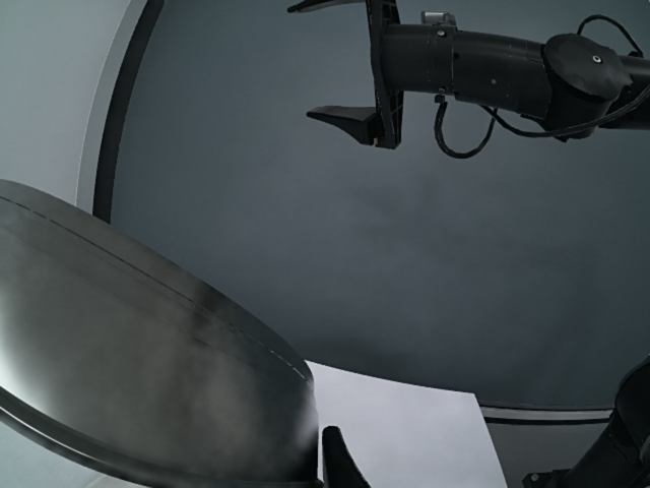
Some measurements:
Which is further into the scene, the surface at (75, 127) or the surface at (530, 445)?
The surface at (75, 127).
Calculate the distance from the surface at (75, 127) to the surface at (277, 159). (Unit: mm)
720 mm.
How far into the scene is the surface at (256, 77), counting from the camera, in mm?
601 mm.
What distance is the surface at (309, 329) from the camera at, in mm?
626 mm.
Compute the depth of the surface at (277, 159) in camera coordinates. (Unit: mm)
606 mm.
I want to know how far the surface at (313, 161) is from the camera. (Unit: mm)
586 mm.
